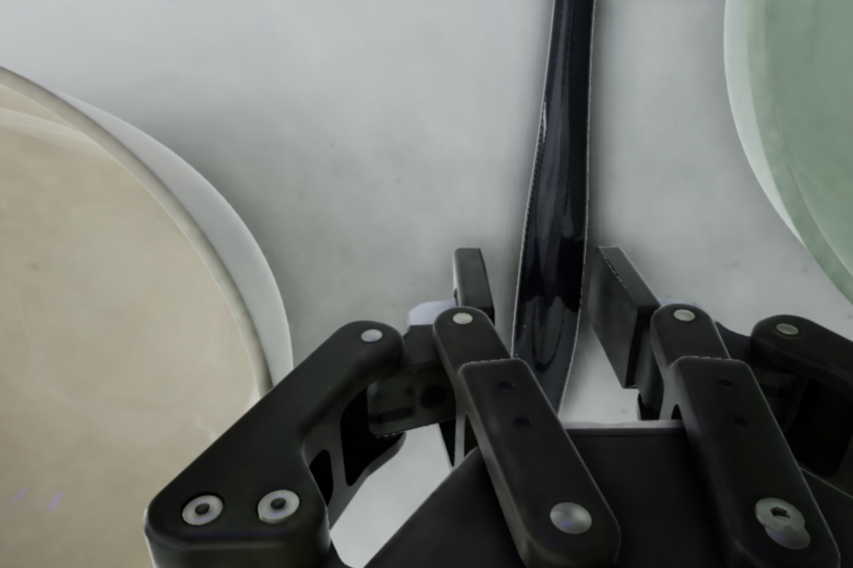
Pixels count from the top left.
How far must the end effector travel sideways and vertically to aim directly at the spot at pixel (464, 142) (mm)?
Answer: 19 left and 32 up
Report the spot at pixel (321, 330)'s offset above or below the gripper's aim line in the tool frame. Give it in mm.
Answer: 26 down
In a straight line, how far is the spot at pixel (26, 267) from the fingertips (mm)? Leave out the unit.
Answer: 158
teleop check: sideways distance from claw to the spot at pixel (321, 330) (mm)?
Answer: 64 left
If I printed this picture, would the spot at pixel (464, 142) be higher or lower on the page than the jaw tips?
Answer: higher
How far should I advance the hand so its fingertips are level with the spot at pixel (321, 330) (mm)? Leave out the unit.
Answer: 15
